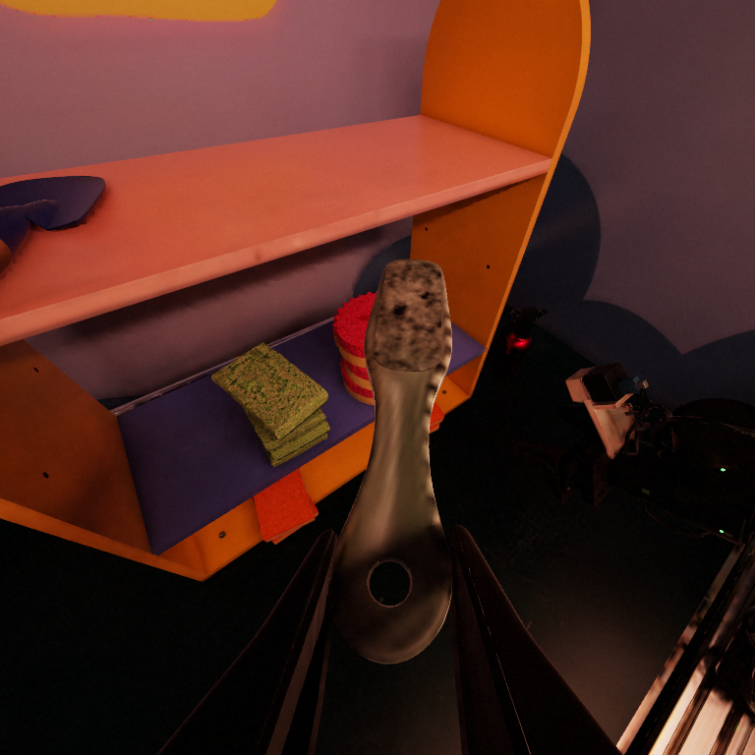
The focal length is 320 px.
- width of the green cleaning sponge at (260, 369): 71 millimeters
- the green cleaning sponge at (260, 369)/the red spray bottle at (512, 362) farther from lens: the red spray bottle
